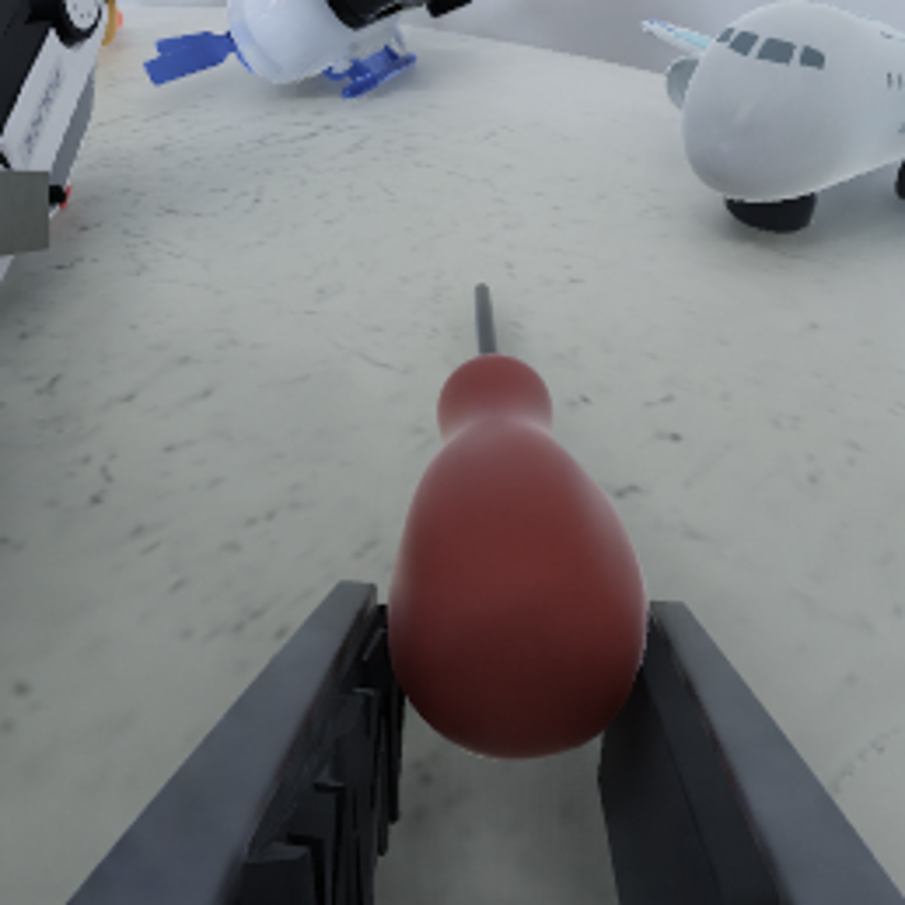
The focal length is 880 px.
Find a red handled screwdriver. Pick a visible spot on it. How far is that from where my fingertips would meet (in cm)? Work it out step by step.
Where the fingertips would meet: pixel (505, 691), depth ≈ 8.7 cm
Red handled screwdriver: pixel (504, 595), depth ≈ 6.2 cm
Ahead = object depth - fingertip depth = 6.2 - 8.7 = -2.5 cm
Right of the fingertips ≈ -0.1 cm
Down from the fingertips ≈ -1.0 cm
Distance = sqrt(ahead^2 + right^2 + down^2) = sqrt((-2.5)^2 + (-0.1)^2 + (-1.0)^2) = 2.7 cm
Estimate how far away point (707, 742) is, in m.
0.056
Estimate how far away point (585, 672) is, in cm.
6.3
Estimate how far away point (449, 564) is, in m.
0.065
